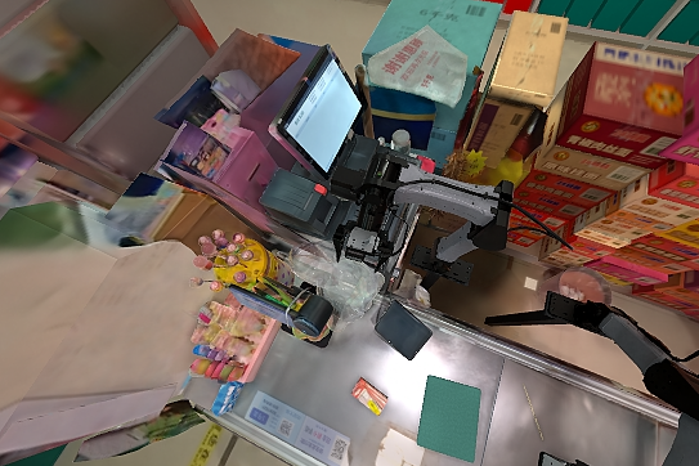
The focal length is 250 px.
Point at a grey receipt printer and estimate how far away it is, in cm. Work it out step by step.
Position in the image: (305, 196)
Endpoints: (266, 187), (335, 218)
Size in pixels = √((335 − 266)² + (218 − 187)²) = 76 px
Actual size ≈ 21.2 cm
Depth = focal length × actual size / size in pixels = 250 × 21.2 / 76 = 69.7 cm
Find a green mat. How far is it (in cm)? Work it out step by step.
Position in the image: (448, 424)
Endpoints: (421, 413), (477, 422)
Size in pixels = √((477 − 421)² + (422 − 413)²) = 57 px
Actual size ≈ 15.9 cm
Depth = focal length × actual size / size in pixels = 250 × 15.9 / 57 = 69.7 cm
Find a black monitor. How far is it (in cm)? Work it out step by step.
Position in the image: (319, 117)
Endpoints: (291, 91), (353, 131)
Size in pixels = √((353 − 291)² + (131 − 91)²) = 74 px
Actual size ≈ 21.3 cm
Depth = focal length × actual size / size in pixels = 250 × 21.3 / 74 = 72.0 cm
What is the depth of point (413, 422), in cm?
72.3
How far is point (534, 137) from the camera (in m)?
0.806
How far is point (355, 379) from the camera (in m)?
0.770
